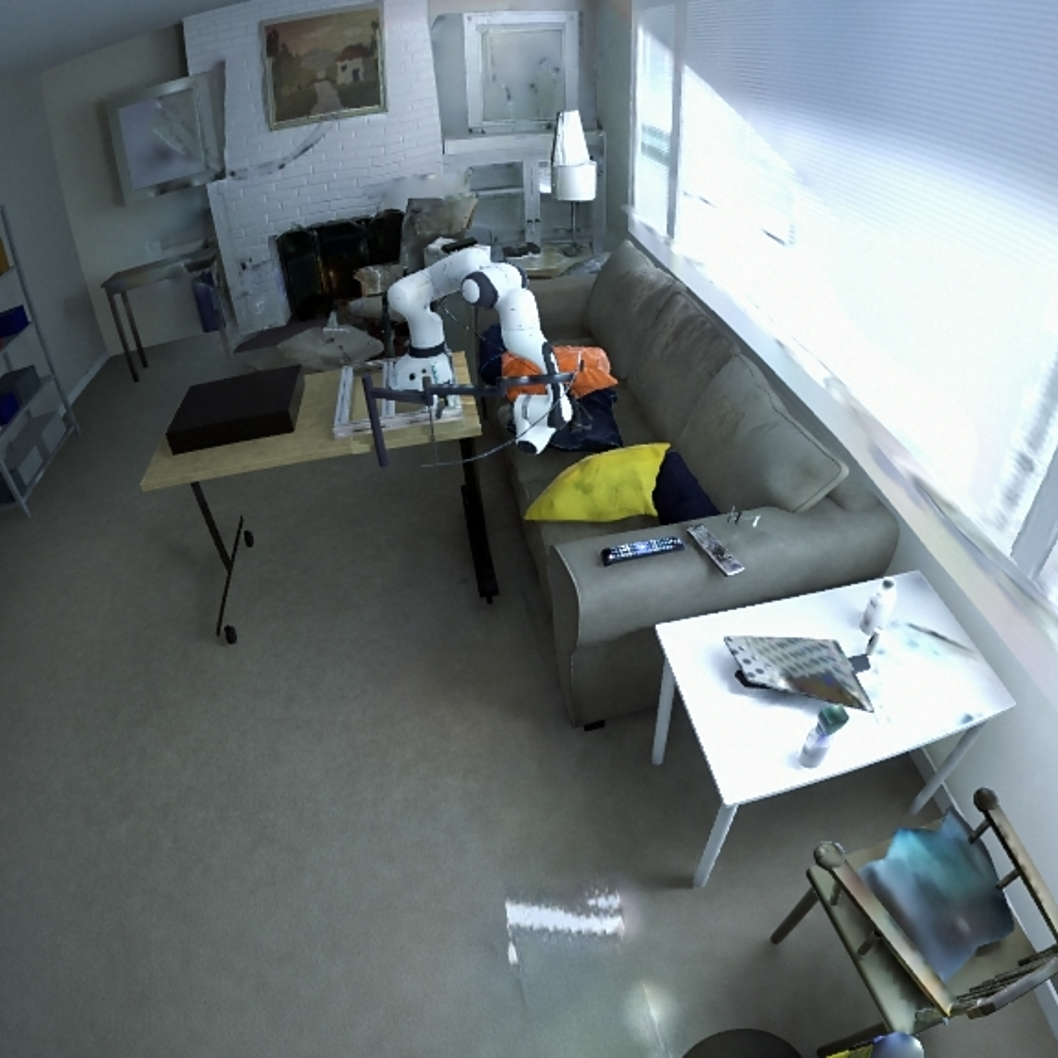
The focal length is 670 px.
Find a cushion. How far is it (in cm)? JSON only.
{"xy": [630, 316], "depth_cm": 276.5}
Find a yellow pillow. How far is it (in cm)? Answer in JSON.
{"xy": [605, 482], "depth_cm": 205.9}
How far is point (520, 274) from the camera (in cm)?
184.5
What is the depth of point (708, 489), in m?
2.066
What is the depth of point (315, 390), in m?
2.273
